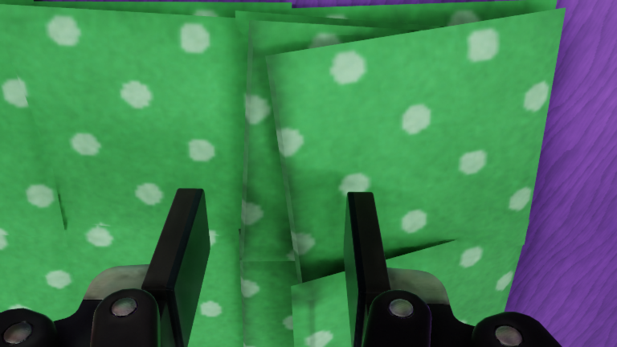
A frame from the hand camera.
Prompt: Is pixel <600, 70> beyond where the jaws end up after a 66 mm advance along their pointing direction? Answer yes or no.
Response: No

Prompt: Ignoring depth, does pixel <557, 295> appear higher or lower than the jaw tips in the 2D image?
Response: Lower

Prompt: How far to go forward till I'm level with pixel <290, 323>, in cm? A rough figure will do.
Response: 2 cm

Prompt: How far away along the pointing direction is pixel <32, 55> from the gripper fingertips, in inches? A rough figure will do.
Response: 1 in

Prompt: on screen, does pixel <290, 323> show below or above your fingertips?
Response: Below

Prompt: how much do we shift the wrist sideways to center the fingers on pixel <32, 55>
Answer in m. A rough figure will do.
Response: Left by 0.07 m

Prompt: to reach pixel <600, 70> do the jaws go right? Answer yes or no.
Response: Yes

